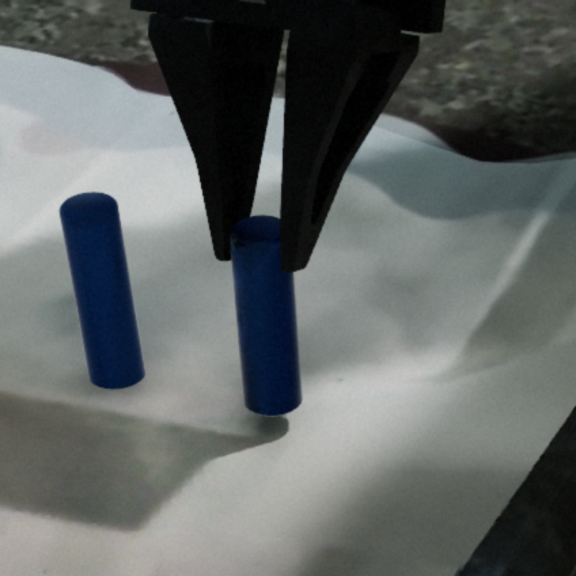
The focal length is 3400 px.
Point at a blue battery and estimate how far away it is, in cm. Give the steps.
Location: (261, 234)
Endpoints: (258, 214), (275, 415)
Apparent size = sqrt((275 - 258)^2 + (415 - 214)^2) = 202 px
True size ≈ 6.4 cm
Distance = focal length * true size / apparent size = 3400 * 6.4 / 202 = 107.7 cm
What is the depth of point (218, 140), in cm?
100.5
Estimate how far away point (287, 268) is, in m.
1.02
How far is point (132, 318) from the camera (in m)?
1.07
